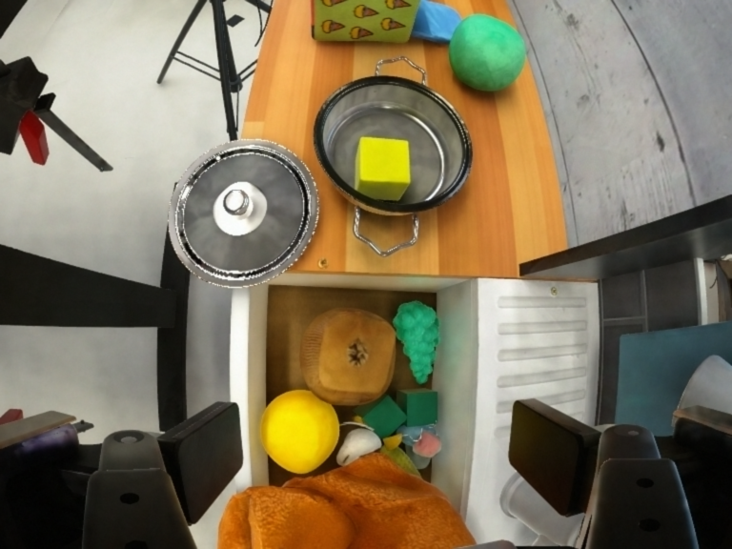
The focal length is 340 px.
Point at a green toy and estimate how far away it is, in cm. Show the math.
Location: (415, 335)
Endpoints: (403, 347), (439, 332)
Apparent size = √((439 - 403)² + (347 - 332)²) = 39 px
Physical size ≈ 3.4 cm
Depth = focal length · physical size / apparent size = 340 · 3.4 / 39 = 29.6 cm
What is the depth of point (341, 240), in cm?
20.9
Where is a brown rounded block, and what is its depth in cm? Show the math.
Location: (359, 365)
Endpoints: (347, 308), (347, 405)
Apparent size = 405 - 308 = 97 px
Physical size ≈ 7.1 cm
Depth = focal length · physical size / apparent size = 340 · 7.1 / 97 = 24.9 cm
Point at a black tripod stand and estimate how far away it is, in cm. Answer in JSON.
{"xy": [226, 77], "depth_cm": 55.1}
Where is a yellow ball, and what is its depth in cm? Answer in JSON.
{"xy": [289, 426], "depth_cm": 21.5}
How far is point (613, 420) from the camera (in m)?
0.19
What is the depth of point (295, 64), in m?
0.23
